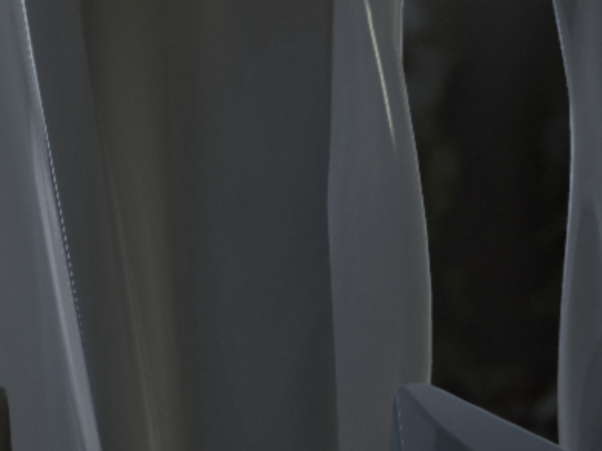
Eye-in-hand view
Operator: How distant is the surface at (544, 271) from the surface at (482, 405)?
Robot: Around 0.7 in
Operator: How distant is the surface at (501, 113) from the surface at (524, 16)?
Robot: Around 0.5 in
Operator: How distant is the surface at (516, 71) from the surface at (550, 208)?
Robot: Around 0.7 in
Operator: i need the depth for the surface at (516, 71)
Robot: Around 7.3 in
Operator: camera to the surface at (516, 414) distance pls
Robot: Around 7.2 in
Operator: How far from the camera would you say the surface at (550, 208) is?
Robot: Around 7.2 in
